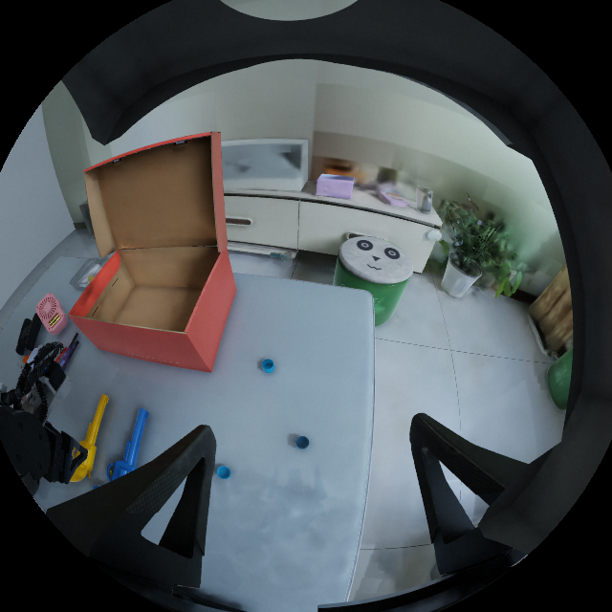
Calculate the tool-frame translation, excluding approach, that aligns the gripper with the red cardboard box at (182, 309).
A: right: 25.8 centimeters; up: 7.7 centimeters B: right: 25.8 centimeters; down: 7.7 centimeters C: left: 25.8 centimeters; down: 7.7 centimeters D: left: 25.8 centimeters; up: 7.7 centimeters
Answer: C: left: 25.8 centimeters; down: 7.7 centimeters
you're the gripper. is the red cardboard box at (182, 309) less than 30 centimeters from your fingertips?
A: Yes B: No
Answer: B: No
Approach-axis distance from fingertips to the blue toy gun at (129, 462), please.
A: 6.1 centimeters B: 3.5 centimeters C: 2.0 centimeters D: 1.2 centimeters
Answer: A: 6.1 centimeters
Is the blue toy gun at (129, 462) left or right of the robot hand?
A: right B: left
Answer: B: left
